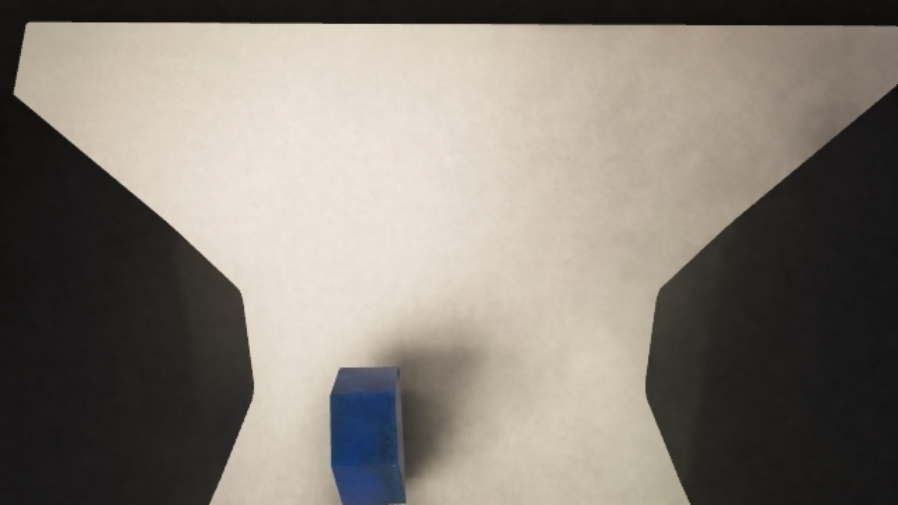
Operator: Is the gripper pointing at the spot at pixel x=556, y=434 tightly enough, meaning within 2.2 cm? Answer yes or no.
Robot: no
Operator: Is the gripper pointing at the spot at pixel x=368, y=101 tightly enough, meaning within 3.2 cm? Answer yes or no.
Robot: yes
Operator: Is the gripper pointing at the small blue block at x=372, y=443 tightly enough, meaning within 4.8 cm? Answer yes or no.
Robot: yes
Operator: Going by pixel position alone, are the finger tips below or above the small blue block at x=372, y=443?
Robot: above
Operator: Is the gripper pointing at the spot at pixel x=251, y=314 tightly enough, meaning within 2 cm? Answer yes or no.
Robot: no
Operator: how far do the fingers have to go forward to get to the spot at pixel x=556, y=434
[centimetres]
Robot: 3.9 cm
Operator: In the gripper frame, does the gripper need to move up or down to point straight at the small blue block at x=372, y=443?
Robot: down
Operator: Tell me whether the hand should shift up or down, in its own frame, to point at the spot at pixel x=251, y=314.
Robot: down
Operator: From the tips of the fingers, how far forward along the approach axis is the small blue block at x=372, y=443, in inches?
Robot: 0.7 in
